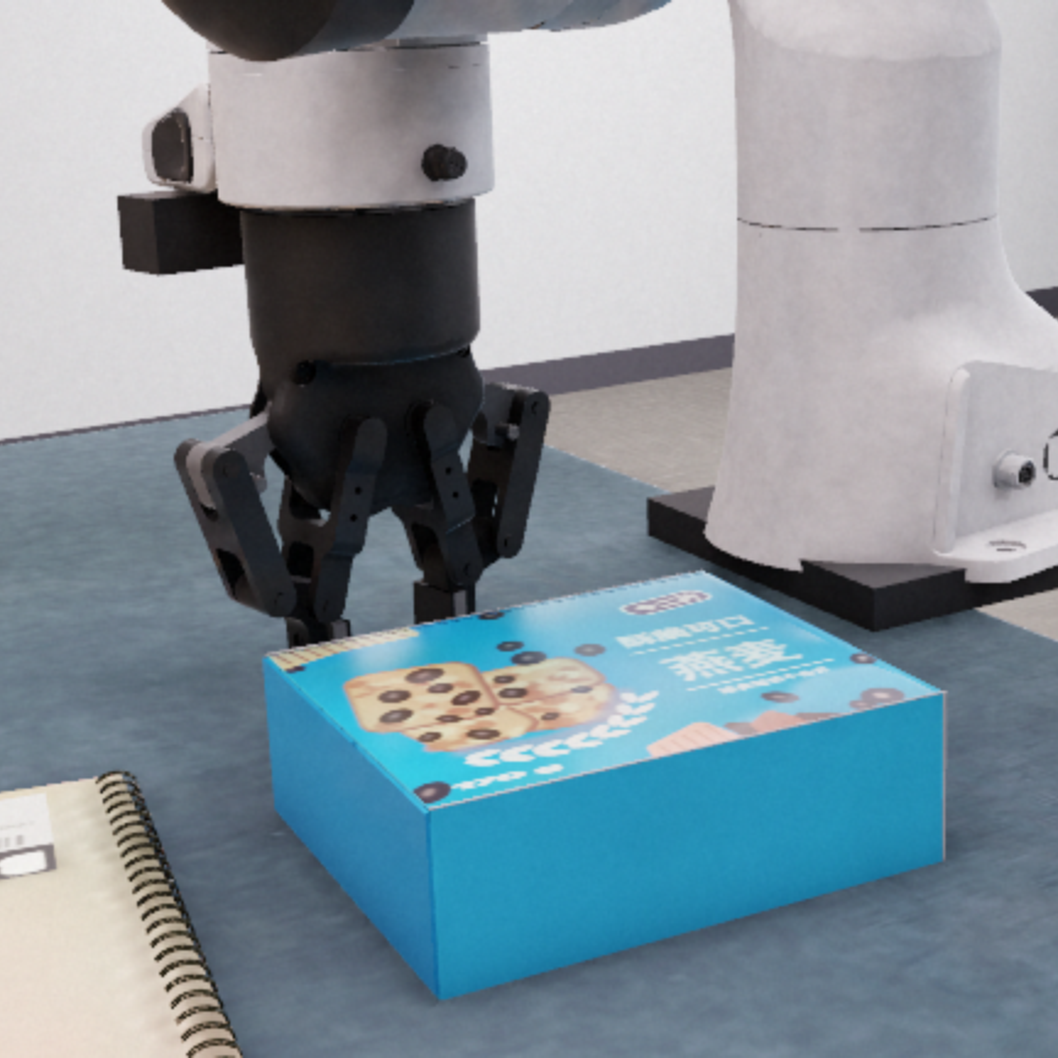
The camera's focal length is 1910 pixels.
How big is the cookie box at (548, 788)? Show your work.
Real span ~ 19.4 cm
Edge pixels: (298, 837), (945, 712)
Apparent span = sqrt((945 - 298)**2 + (837 - 712)**2) = 659 px
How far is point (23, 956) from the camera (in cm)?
51.0
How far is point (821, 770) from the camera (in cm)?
53.6
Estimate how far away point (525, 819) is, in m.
0.495
